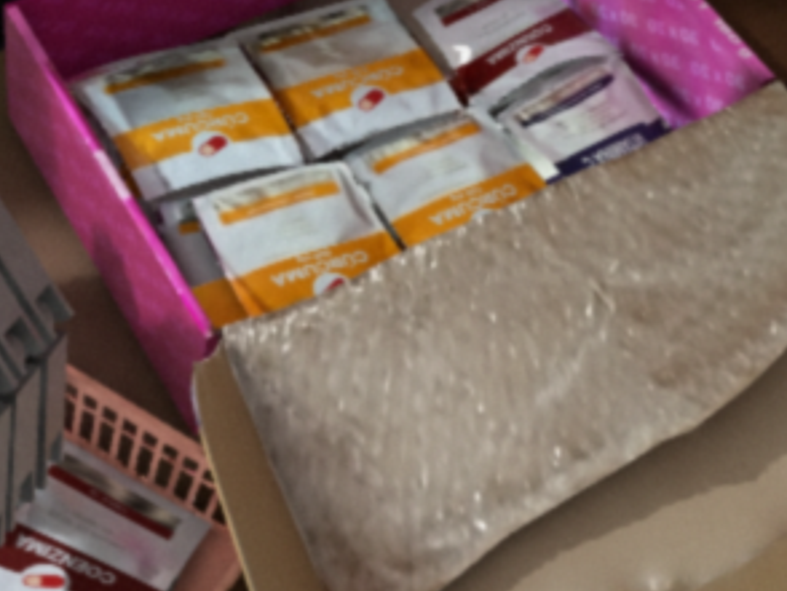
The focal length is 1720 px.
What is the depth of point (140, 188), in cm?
81.9
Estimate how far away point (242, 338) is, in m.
0.72
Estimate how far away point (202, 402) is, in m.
0.64
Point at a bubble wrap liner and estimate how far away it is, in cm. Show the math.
Location: (445, 348)
Edges: (507, 206), (623, 467)
Apparent size = √((623 − 507)² + (467 − 206)²) = 286 px
Real size ≈ 12.4 cm
Distance = focal length × real size ÷ apparent size = 1720 × 12.4 ÷ 286 = 74.6 cm
